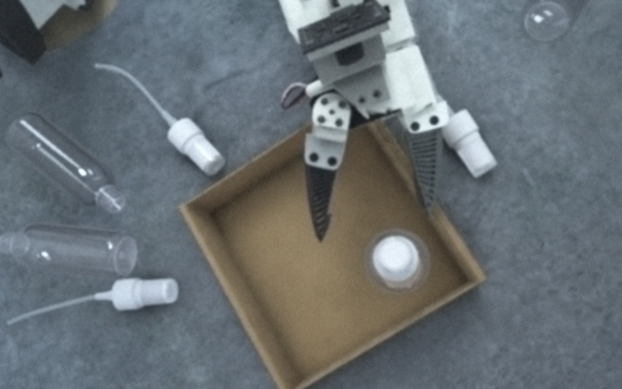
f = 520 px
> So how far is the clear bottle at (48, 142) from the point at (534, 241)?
14.6 inches.
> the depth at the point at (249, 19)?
17.1 inches.
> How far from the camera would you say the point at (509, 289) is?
14.3 inches.
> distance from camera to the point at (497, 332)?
14.1 inches.
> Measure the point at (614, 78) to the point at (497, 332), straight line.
7.8 inches.
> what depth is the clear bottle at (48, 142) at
16.1 inches.
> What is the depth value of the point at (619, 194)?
14.2 inches.
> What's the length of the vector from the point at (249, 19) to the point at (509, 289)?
11.5 inches.
